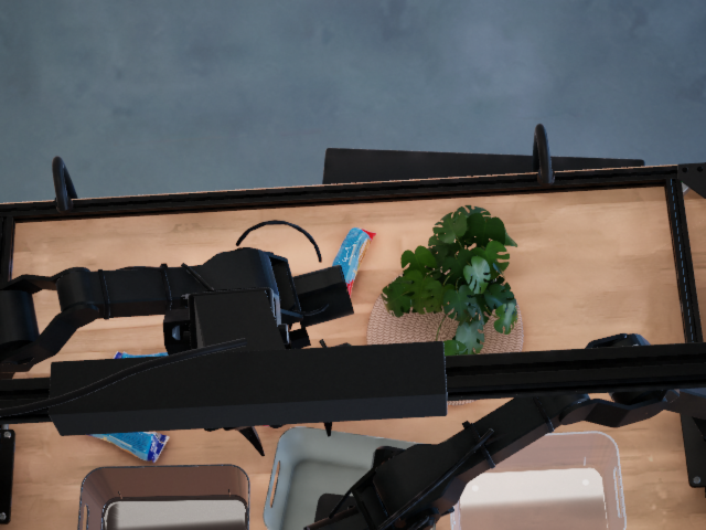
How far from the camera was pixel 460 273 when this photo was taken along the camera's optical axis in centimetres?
207.1

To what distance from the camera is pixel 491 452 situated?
1.689 meters

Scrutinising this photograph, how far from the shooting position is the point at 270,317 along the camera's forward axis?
989mm

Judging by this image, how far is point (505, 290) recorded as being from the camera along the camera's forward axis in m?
2.091

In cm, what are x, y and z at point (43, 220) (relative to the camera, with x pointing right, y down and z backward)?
(-40.7, -5.9, -226.7)

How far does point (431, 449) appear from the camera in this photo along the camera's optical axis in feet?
5.613

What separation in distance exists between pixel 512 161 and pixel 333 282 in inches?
35.28

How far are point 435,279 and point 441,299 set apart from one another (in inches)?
1.68

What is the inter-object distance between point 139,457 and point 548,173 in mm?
630

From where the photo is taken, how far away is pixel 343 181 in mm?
2690

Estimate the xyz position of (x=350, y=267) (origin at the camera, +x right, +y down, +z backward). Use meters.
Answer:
(-0.004, 0.004, -2.191)

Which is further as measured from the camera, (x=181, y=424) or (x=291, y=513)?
(x=291, y=513)

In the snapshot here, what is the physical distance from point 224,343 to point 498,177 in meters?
1.325

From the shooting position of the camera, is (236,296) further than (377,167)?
No

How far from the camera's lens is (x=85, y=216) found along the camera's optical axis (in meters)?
2.264

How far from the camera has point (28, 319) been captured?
1762 millimetres
